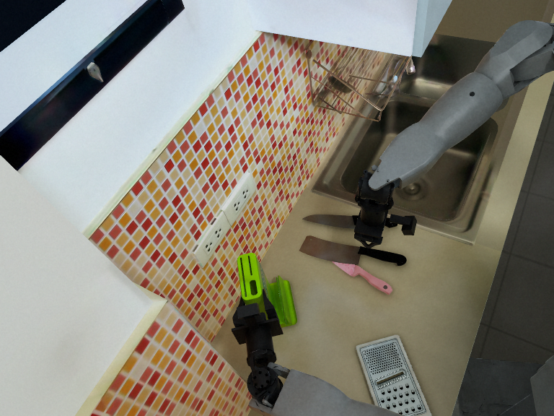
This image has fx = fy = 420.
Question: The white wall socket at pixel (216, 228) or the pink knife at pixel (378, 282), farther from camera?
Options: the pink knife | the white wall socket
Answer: the pink knife

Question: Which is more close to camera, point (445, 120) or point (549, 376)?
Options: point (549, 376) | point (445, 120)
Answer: point (445, 120)

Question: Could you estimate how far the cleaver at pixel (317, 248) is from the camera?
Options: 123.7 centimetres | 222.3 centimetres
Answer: 123.7 centimetres

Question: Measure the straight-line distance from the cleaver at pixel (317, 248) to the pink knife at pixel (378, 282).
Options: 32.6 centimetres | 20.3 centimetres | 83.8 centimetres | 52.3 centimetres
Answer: 20.3 centimetres

